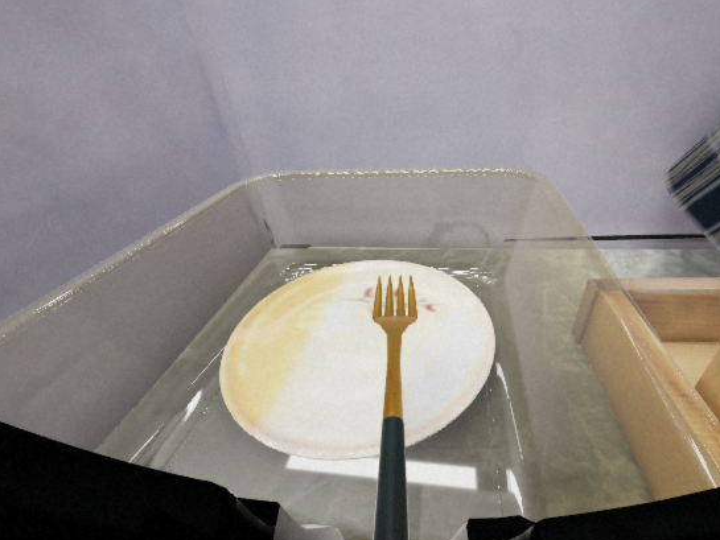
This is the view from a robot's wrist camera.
Measured from the camera, the farther of pixel (404, 1) and pixel (20, 178) is pixel (404, 1).
A string stretched from pixel (20, 178) to pixel (404, 1) would measure 32.7 centimeters.
The Euclidean distance from pixel (94, 95) to pixel (679, 116) measures 50.1 centimeters.
Pixel (94, 95) lies at roughly 27.3 centimeters from the camera.
From where the picture was taken, pixel (175, 67) is about 34.0 centimeters away.
Pixel (333, 337) appears at a camera distance of 27.0 centimeters.
